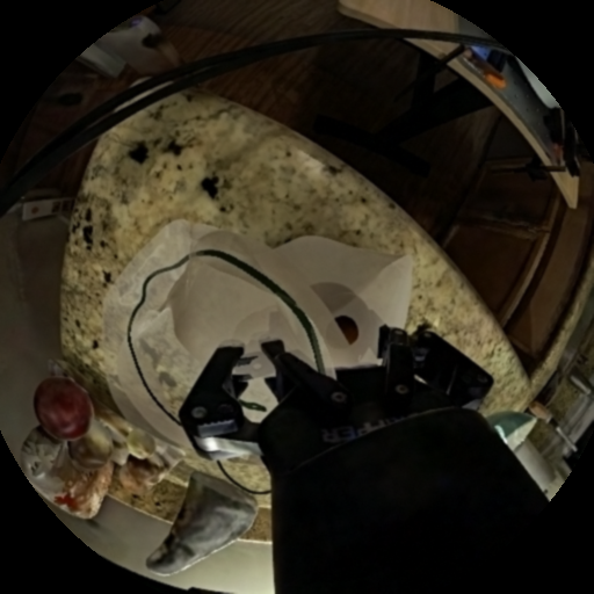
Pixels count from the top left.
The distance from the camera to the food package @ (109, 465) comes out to 24.6 cm.
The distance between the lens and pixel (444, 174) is 94.8 cm.
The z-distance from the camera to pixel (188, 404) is 6.9 cm.
